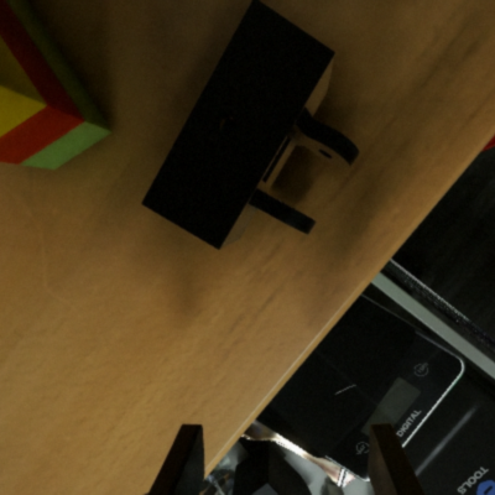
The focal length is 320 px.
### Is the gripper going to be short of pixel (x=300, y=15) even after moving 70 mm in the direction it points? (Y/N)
N

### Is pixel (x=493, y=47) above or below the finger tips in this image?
In the image, pixel (x=493, y=47) is above the finger tips.

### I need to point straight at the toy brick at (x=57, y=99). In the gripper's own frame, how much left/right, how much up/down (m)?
It's 0.079 m left and 0.119 m up in the gripper's frame.

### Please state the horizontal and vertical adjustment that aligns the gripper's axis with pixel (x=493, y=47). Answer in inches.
The sideways and vertical offset from the gripper's axis to pixel (x=493, y=47) is 3.5 in right and 5.9 in up.

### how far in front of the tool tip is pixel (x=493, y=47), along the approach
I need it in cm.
Roughly 4.8 cm ahead of the tips.

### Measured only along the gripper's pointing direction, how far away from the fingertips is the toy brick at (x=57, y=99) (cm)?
1.4 cm ahead.

